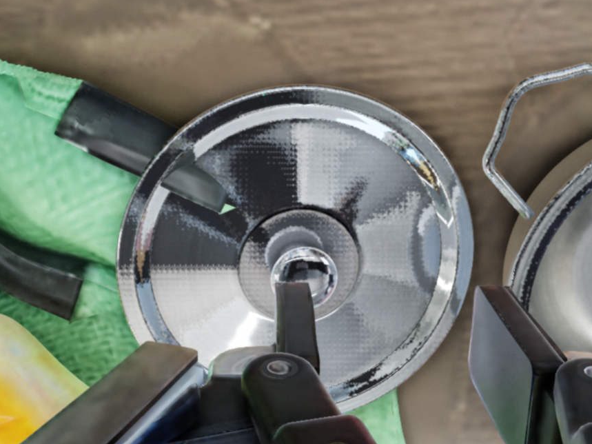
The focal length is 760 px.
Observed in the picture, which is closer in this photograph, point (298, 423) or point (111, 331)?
point (298, 423)

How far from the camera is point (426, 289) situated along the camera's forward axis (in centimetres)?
21.6

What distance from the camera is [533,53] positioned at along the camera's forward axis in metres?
0.200

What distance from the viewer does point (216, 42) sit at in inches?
7.88

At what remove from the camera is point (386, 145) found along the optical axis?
0.201 m

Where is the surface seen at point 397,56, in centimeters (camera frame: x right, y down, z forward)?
(2.7, -4.4, 20.1)

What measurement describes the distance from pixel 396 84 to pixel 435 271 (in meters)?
0.054

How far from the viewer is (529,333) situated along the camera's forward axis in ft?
0.470

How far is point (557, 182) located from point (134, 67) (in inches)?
4.54

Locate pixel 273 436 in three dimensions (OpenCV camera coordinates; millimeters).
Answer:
(-3, 29, 103)

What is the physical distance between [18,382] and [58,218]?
0.043m

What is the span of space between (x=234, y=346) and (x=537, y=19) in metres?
0.119

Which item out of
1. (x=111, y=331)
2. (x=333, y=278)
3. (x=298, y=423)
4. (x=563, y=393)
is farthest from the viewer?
(x=111, y=331)

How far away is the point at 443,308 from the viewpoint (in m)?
0.217

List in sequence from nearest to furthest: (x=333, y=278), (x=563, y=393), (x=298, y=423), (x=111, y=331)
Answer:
(x=298, y=423) < (x=563, y=393) < (x=333, y=278) < (x=111, y=331)

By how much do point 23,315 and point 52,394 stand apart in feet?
0.101

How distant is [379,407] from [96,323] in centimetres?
8.9

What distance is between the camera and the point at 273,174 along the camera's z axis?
19.8cm

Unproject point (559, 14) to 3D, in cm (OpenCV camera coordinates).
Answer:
(6.8, -5.4, 19.7)

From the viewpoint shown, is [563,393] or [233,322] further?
[233,322]

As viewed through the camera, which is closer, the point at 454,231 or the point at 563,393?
the point at 563,393

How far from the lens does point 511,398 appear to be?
0.144 metres

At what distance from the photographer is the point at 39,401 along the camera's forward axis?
195 millimetres
